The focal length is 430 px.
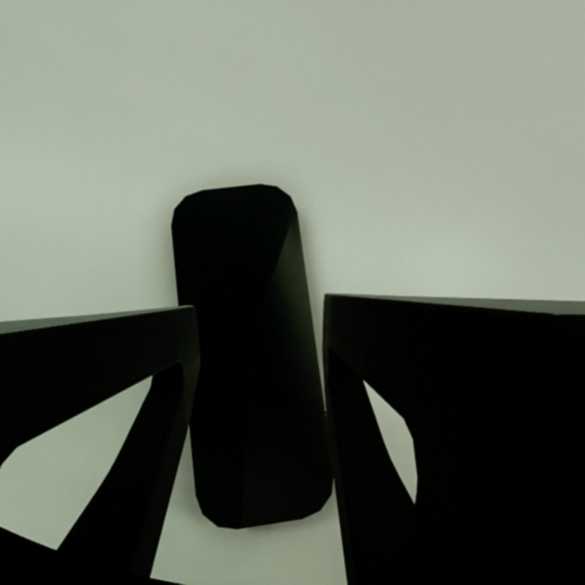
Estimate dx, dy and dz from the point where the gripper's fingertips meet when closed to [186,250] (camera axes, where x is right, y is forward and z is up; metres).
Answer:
(-0.029, 0.053, 0.022)

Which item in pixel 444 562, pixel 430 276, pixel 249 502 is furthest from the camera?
pixel 430 276

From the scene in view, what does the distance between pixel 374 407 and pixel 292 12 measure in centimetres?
16.0

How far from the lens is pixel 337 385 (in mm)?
77

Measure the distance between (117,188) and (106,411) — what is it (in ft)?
0.272

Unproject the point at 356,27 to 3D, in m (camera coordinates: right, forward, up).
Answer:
(0.026, 0.174, 0.108)

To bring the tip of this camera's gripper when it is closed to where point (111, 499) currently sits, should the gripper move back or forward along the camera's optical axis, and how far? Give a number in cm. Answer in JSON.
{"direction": "back", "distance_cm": 2.9}

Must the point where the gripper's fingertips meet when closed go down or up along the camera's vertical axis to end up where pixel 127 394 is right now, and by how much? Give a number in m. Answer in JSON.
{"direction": "down", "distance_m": 0.028}

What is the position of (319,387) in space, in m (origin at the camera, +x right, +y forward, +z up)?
(0.009, 0.142, -0.031)

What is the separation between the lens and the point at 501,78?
0.171 meters

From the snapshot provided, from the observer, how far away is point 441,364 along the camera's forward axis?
1.04 inches

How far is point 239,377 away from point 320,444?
0.034m

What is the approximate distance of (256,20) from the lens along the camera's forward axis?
0.572 feet

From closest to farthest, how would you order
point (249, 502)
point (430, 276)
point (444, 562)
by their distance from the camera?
point (444, 562)
point (249, 502)
point (430, 276)

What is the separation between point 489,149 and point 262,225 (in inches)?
3.72

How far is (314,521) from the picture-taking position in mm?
145

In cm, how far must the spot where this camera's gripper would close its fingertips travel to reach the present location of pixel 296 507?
7.4

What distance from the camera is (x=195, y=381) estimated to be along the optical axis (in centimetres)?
9.0

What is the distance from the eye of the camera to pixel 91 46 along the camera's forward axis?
17.2 cm

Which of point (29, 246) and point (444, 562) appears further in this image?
point (29, 246)

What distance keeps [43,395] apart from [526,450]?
39mm

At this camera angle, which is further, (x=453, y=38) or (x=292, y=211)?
(x=453, y=38)

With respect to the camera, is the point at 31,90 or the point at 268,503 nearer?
the point at 268,503

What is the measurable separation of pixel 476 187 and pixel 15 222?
0.176m

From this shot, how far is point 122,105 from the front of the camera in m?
0.168

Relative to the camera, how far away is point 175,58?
172 mm

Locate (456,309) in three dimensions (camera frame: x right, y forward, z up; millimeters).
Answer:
(9, 24, -1)
